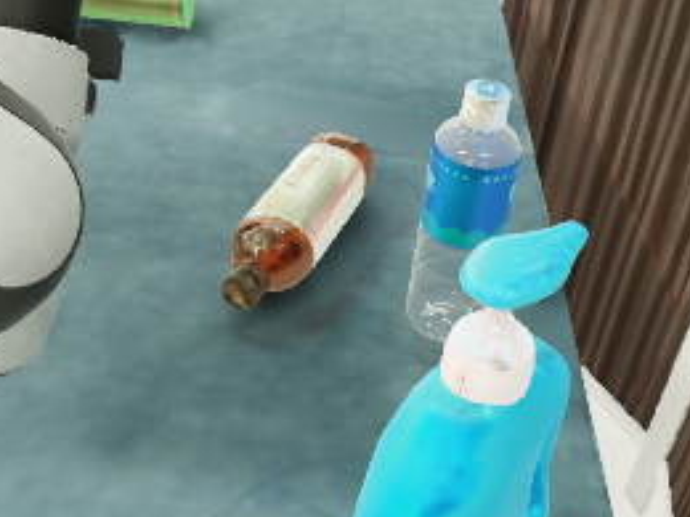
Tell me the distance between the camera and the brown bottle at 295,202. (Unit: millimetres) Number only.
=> 754
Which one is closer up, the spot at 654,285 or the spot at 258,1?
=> spot at 258,1
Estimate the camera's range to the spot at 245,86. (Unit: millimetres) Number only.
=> 996
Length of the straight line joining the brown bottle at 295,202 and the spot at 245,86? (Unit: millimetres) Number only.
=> 283
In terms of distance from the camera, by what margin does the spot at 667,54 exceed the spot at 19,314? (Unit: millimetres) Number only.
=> 780
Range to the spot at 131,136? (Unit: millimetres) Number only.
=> 910
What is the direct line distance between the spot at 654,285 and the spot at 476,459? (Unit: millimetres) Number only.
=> 1054
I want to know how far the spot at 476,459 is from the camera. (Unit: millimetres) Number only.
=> 375
